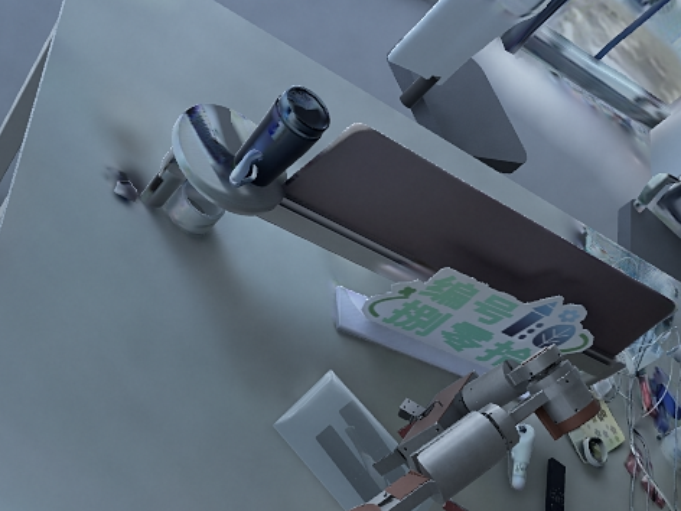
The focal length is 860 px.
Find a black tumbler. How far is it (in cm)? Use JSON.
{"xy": [284, 149], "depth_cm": 123.9}
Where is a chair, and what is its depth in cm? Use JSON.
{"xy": [430, 91], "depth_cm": 268.7}
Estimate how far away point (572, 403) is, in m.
1.096
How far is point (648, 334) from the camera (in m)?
2.022
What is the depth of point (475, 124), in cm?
276.3
